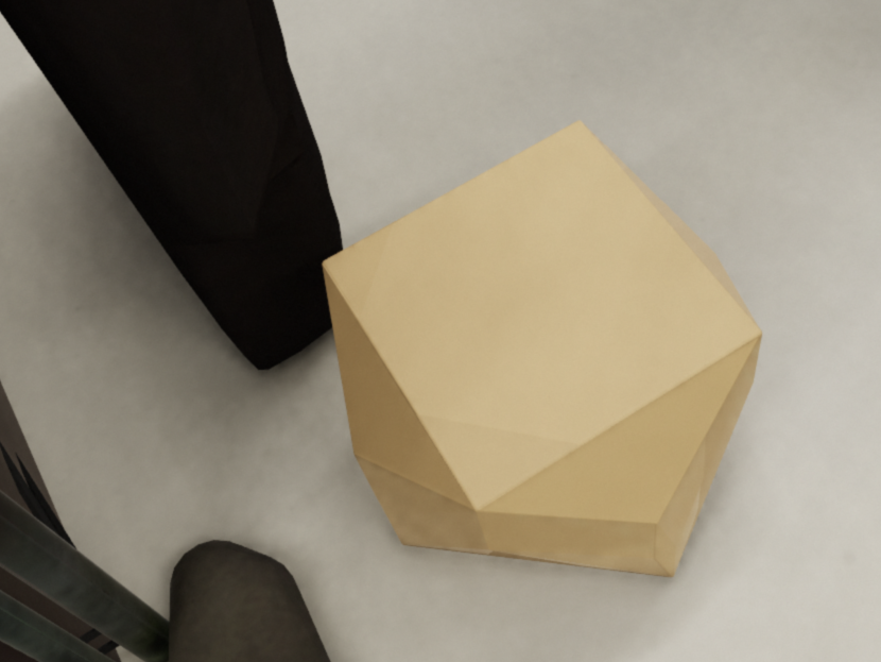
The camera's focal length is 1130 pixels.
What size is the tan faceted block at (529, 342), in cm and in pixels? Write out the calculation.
True size ≈ 25.6 cm
Opposite edges: (447, 192), (657, 575)
Size in the image = √((657 − 447)² + (575 − 192)²) = 437 px
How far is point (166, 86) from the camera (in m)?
0.43
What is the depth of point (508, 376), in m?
0.59
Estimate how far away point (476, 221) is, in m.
0.64
